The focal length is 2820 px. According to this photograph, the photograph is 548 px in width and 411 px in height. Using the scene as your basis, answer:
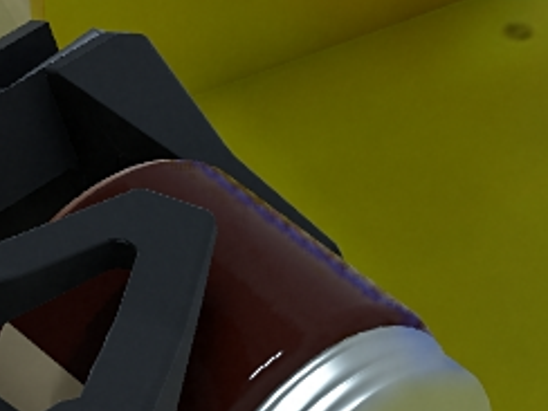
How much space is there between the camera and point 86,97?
0.513 meters

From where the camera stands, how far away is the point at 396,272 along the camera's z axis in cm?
92.6

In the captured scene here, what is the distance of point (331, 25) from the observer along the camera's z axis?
3.320 ft

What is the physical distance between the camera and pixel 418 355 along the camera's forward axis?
0.434 meters

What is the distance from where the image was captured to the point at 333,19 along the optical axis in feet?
3.316

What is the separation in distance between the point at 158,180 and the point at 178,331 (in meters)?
0.060

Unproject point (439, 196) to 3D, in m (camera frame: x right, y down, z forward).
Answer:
(0.056, -0.003, 0.954)

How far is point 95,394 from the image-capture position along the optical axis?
14.82 inches

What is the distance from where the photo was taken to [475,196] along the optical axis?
3.127 feet

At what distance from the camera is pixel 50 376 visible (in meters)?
0.440

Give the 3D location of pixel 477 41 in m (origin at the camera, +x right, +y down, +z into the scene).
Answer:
(0.073, -0.059, 1.017)

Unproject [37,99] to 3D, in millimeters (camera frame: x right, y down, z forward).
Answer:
(-44, -20, 522)

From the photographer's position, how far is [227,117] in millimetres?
989
